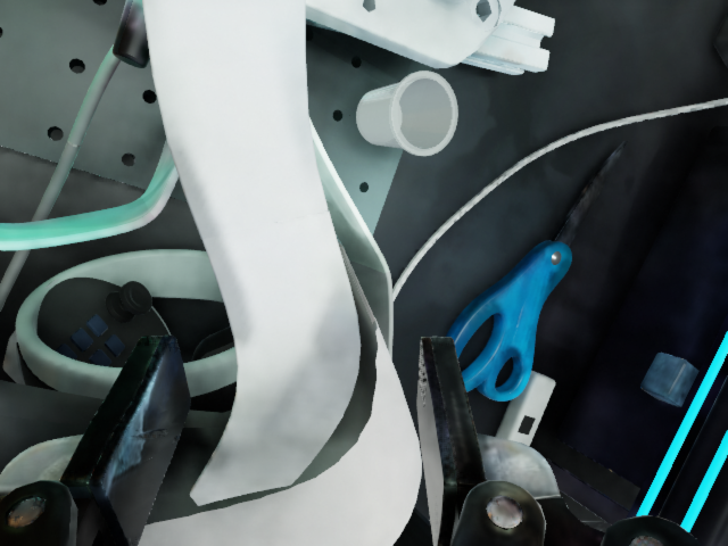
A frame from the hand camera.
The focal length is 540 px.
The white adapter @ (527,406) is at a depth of 0.361 m.
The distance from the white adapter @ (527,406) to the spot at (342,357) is 0.265 m.
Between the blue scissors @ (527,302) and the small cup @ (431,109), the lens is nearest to the small cup.
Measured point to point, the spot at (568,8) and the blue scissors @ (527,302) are 0.178 m apart.
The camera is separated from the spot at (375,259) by 0.223 m.
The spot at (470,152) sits 0.309 m from the camera.
